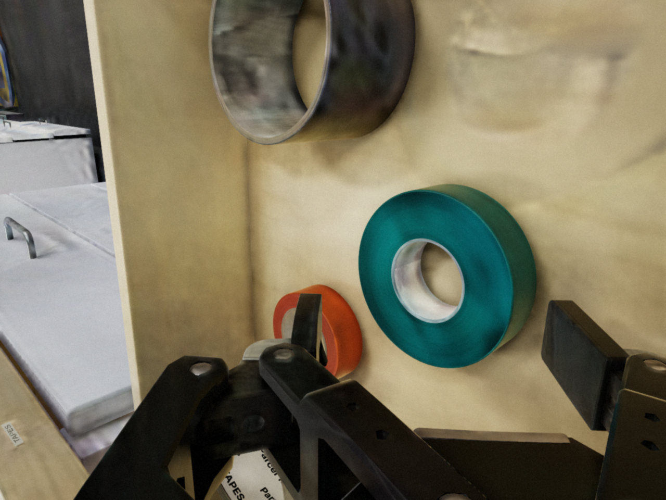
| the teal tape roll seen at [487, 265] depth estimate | 17.8 centimeters |
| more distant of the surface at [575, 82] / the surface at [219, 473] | the surface at [575, 82] |
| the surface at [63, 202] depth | 84.4 centimeters |
